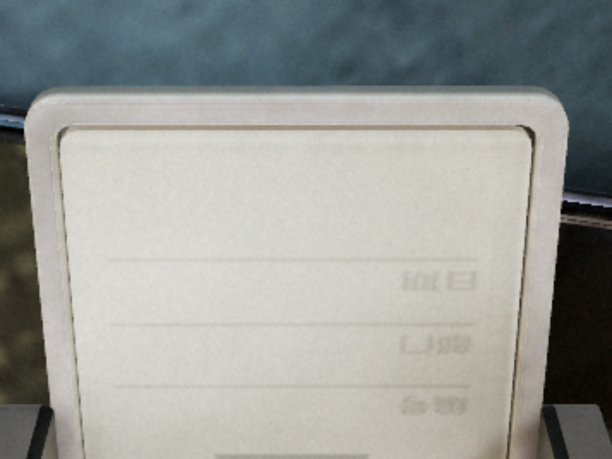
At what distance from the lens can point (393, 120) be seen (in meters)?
0.15

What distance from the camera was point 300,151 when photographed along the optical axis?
0.519 feet

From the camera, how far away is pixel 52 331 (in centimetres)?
16.6

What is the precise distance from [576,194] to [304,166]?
85 millimetres

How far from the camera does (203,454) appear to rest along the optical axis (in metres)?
0.17

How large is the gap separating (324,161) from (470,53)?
0.255 ft

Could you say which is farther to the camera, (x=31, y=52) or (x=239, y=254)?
(x=31, y=52)

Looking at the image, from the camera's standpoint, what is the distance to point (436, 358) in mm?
169

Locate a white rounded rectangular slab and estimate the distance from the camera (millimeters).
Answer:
[355,389], 171 millimeters

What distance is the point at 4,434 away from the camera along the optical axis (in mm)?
166

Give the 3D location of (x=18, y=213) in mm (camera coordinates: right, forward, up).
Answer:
(-44, 232, 2)

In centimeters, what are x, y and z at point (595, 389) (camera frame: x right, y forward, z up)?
(4.7, 24.6, -2.6)

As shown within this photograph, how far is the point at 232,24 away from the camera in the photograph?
227 millimetres

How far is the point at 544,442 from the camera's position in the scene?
0.17m

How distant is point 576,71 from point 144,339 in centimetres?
9.4
